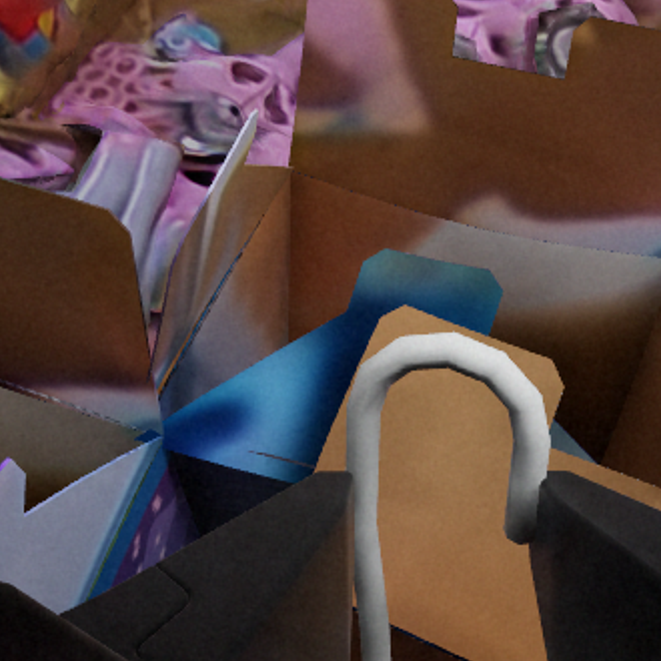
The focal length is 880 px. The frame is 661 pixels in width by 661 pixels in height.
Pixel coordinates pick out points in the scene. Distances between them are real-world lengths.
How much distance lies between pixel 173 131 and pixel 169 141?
0.064 ft

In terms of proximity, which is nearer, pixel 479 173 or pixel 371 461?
pixel 371 461

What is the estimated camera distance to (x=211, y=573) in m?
0.063

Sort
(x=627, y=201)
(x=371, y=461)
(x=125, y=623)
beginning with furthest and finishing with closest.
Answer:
(x=627, y=201)
(x=371, y=461)
(x=125, y=623)

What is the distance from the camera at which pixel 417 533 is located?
0.185 m

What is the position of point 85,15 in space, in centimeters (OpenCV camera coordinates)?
(-27.9, -36.1, 99.8)

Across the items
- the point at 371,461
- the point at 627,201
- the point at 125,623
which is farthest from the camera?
the point at 627,201

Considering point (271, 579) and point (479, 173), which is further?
point (479, 173)

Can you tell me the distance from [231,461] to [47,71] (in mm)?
840

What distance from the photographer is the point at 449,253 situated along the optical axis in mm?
264

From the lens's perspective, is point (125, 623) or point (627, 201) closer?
point (125, 623)

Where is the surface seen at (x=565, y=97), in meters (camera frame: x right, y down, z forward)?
(0.063, -0.062, 0.228)

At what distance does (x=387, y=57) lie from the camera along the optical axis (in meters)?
0.234

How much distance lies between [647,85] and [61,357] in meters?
0.165

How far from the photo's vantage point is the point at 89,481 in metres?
0.185

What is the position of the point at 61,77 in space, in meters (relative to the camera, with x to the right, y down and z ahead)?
(-0.291, -0.276, 0.955)

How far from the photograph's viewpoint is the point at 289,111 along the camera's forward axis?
0.834m

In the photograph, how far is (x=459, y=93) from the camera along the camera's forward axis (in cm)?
23.3

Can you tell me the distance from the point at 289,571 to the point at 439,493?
12.5 centimetres

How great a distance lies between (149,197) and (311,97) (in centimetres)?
54.8

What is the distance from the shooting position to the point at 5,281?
0.690 ft

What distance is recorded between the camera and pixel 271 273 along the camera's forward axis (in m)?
0.285

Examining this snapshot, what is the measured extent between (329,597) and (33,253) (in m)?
0.147
